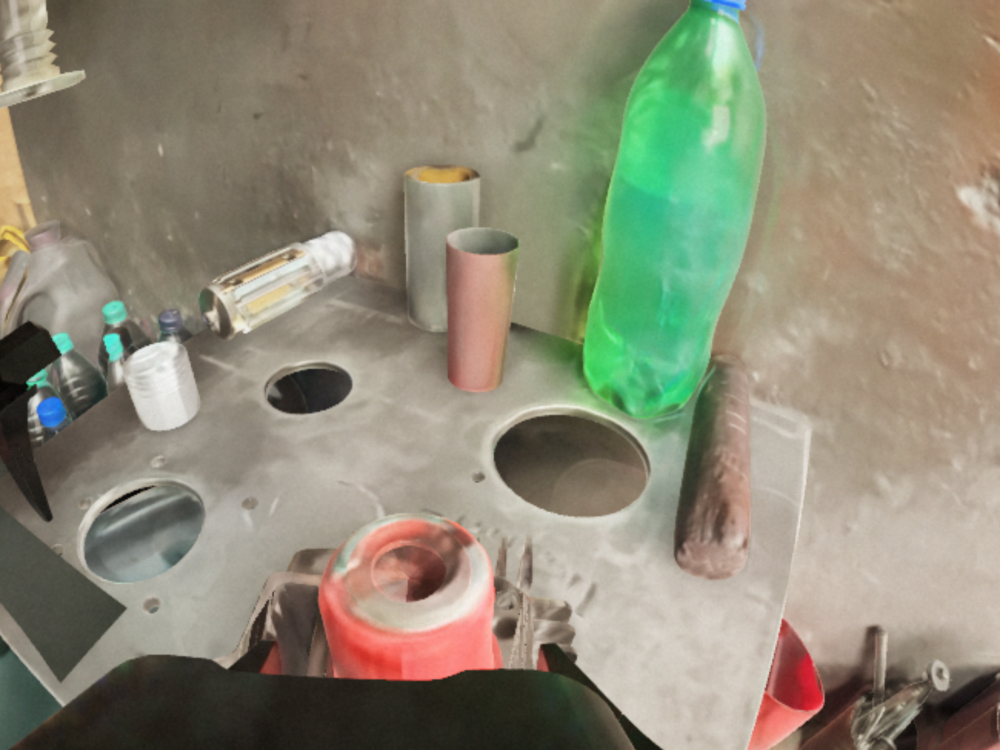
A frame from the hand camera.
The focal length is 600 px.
[INFO] point (663, 258) from fingertips, gripper axes: 0.13 meters right, then 0.09 meters up, then 0.20 meters forward
[INFO] Own-frame vertical fingertip shift toward the green plastic bottle at (688, 106): up
[INFO] end effector lateral offset to the hanging drill: 0.09 meters left
[INFO] claw tip to the brown rod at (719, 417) distance: 0.26 meters
